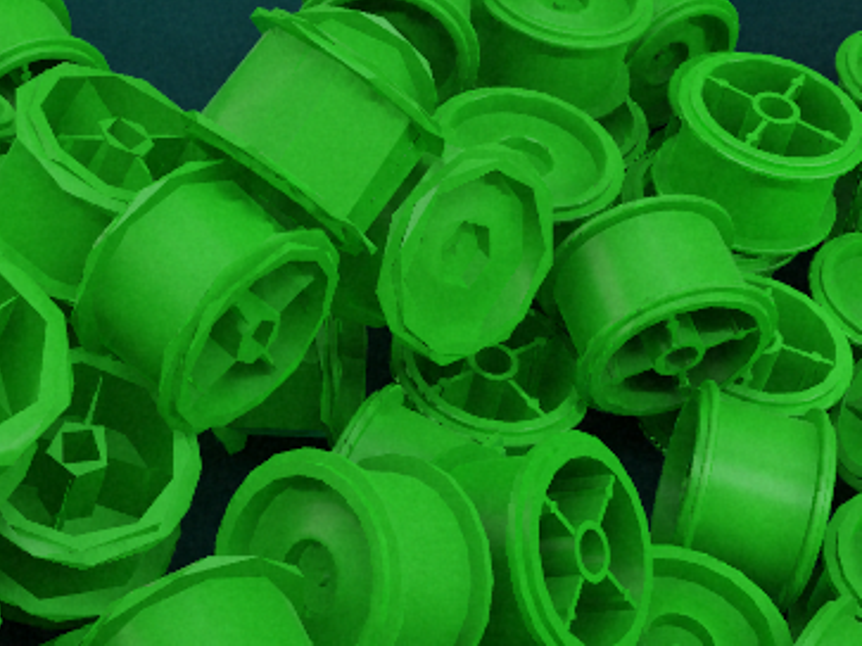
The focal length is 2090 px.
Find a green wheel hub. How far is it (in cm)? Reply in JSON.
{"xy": [656, 328], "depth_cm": 33.5}
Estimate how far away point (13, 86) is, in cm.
38.3
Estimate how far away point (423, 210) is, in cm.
30.5
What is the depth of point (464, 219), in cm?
31.4
